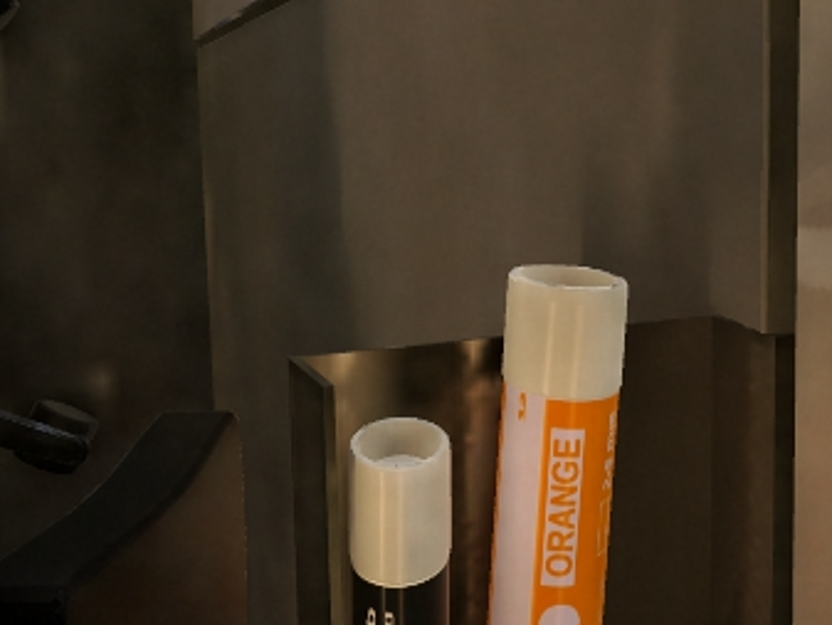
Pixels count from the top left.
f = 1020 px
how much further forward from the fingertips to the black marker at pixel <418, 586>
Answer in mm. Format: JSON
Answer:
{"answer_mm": 37}
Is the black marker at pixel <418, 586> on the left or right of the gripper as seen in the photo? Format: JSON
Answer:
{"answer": "left"}
